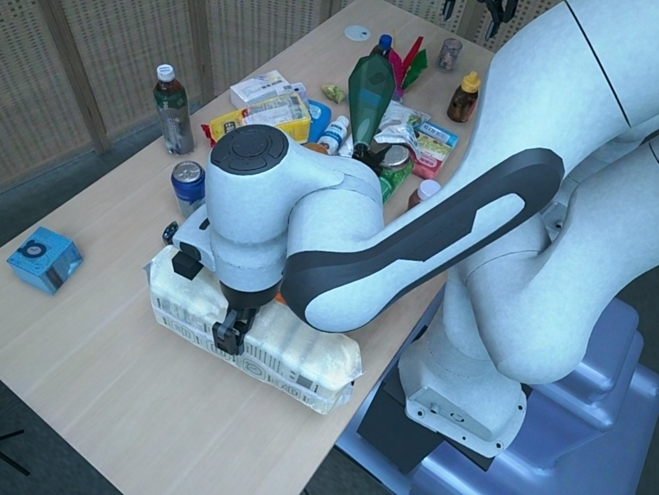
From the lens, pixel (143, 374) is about 0.838 m away.
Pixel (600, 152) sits 0.922 m from the camera.
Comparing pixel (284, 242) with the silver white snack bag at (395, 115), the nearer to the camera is pixel (284, 242).
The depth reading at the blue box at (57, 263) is 0.880 m.
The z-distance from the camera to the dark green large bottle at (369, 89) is 1.121 m.
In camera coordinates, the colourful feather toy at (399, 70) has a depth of 1.227 m.
